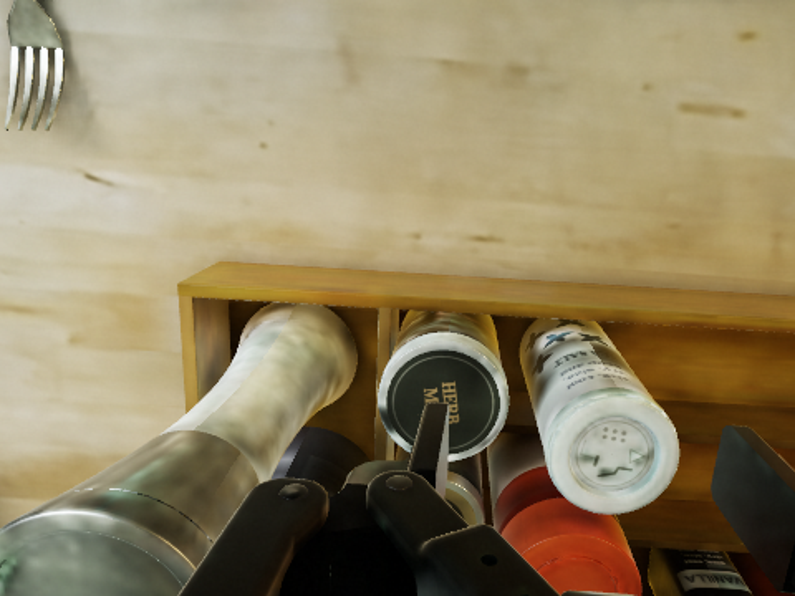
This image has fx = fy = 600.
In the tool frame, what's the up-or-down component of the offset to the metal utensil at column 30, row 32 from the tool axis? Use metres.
up 0.132 m
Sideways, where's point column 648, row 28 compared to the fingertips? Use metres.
right 0.055 m
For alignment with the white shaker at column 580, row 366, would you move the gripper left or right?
right
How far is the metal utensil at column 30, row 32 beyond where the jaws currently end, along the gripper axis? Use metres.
0.153 m
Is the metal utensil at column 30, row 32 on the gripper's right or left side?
left
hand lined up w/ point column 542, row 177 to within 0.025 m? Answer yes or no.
no
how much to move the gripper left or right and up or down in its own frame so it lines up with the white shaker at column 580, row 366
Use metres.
right 0.015 m, then down 0.011 m
